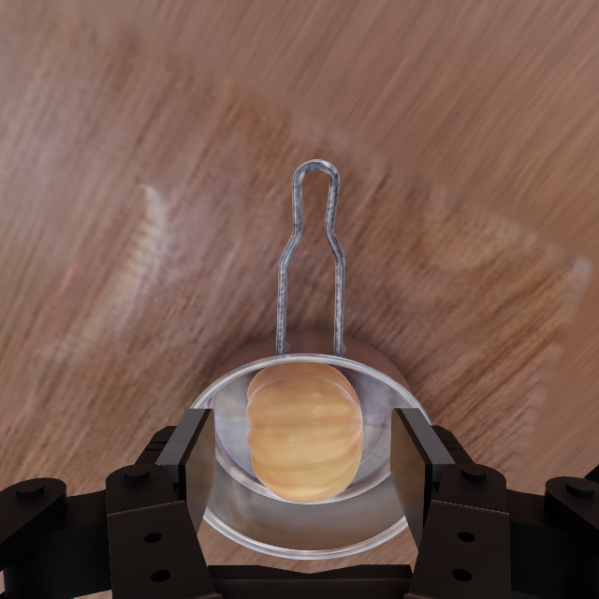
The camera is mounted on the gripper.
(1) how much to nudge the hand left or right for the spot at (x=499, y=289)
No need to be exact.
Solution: Right by 7 cm.
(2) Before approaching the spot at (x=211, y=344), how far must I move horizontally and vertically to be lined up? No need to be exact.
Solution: Left by 4 cm, then up by 1 cm.
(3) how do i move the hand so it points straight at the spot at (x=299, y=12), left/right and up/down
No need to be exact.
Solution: Left by 0 cm, then up by 12 cm.
